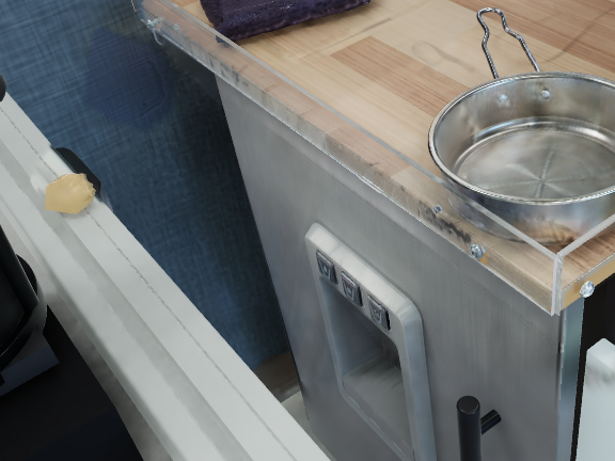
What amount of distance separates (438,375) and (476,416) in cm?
7.1

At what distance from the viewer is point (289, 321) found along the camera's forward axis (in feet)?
2.366

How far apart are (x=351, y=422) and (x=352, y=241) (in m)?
0.260

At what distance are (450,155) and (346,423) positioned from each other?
0.413 m

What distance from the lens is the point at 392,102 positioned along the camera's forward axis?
1.388ft

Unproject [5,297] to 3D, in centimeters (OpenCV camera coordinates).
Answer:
(-11.4, 2.5, 31.2)

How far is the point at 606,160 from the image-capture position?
35.9 cm

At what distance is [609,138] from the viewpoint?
1.207 feet

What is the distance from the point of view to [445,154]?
0.367 m

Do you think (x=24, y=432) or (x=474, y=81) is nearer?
(x=24, y=432)

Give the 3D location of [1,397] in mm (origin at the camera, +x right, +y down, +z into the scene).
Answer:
(-119, 65, 321)

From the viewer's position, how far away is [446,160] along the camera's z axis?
14.52 inches

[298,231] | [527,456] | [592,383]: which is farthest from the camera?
[298,231]

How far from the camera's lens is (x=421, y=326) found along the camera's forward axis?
0.479 metres

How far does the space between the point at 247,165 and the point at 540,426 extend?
29.8cm

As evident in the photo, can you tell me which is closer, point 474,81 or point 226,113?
point 474,81

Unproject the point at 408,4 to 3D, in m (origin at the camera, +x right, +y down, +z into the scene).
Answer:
(0.063, -0.141, 0.503)

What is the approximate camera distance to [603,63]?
1.375 ft

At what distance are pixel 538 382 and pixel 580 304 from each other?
63 millimetres

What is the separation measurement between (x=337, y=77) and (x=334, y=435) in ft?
1.442

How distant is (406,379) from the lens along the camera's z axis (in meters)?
0.516

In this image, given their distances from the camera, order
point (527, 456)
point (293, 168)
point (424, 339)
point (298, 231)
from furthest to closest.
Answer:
point (298, 231) > point (293, 168) > point (424, 339) > point (527, 456)

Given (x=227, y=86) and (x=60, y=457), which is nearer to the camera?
(x=60, y=457)
